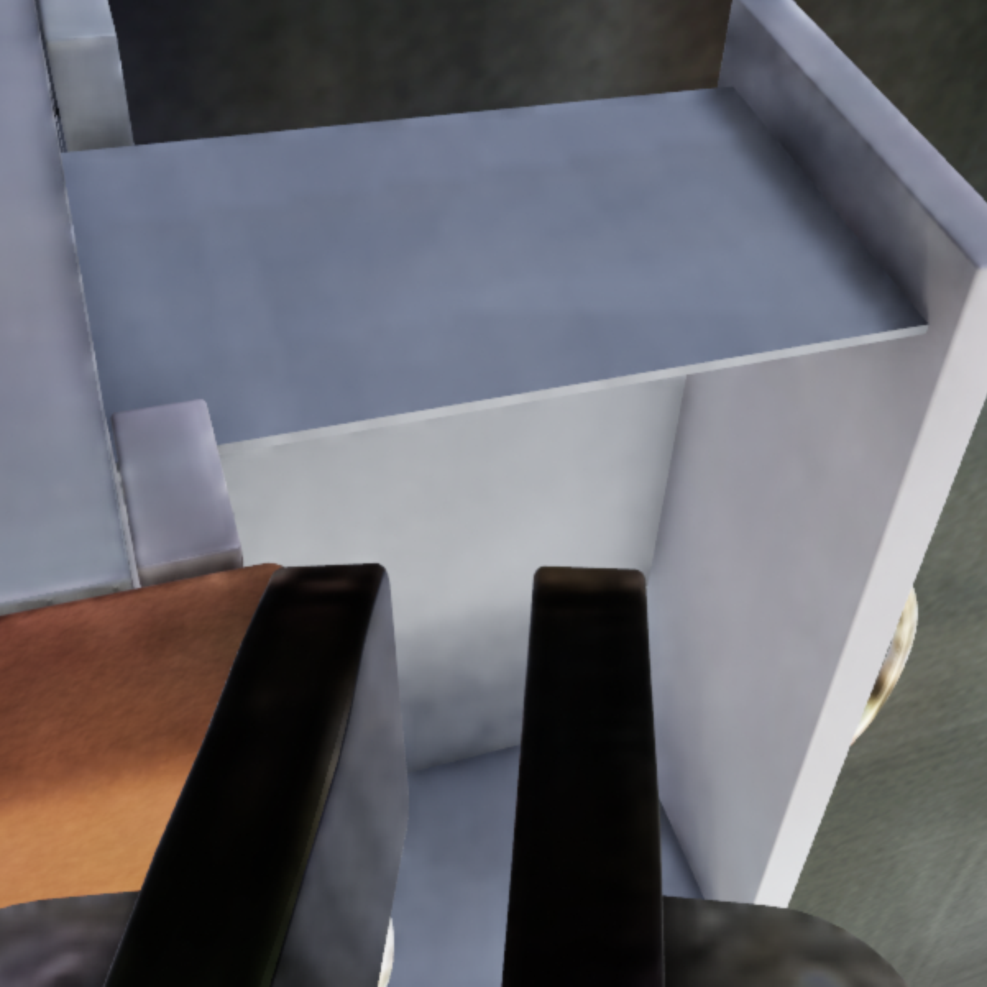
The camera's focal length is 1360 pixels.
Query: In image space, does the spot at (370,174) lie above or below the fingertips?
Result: above
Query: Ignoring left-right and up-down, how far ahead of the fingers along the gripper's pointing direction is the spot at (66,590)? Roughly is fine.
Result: 0.12 m
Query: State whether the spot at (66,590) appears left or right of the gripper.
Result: left
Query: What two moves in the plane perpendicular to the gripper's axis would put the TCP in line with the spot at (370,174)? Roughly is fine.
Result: left: 0.06 m and down: 0.05 m
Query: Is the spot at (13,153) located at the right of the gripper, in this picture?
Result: no
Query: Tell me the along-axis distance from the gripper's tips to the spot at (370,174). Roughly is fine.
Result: 0.30 m
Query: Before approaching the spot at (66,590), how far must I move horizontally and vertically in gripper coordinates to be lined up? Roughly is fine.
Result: left: 0.08 m and down: 0.07 m
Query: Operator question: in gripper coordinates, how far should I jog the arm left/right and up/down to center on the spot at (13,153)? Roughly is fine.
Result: left: 0.13 m and down: 0.03 m
